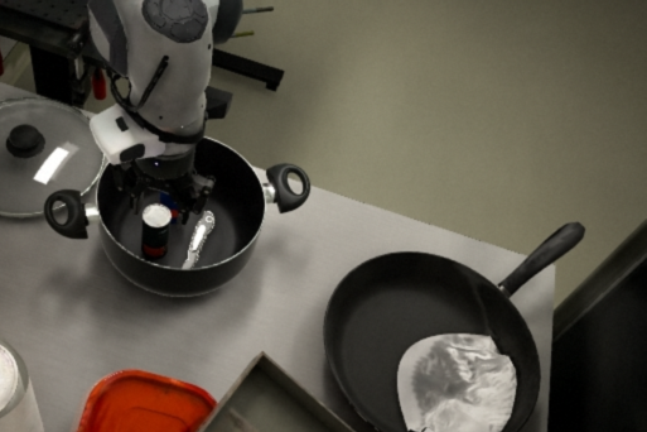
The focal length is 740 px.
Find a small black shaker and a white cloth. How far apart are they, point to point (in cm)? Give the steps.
Small black shaker: pixel (159, 219), depth ~ 104.1 cm
White cloth: pixel (474, 393), depth ~ 102.8 cm
Difference across the image ~ 50.5 cm
Depth difference = 104.1 - 102.8 = 1.3 cm
Distance = sqrt(difference across the image**2 + depth difference**2) = sqrt(50.5**2 + 1.3**2) = 50.5 cm
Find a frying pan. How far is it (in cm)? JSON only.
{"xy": [396, 300], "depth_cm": 112.1}
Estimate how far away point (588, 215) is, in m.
2.52
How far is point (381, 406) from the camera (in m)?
1.02
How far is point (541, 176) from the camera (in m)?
2.59
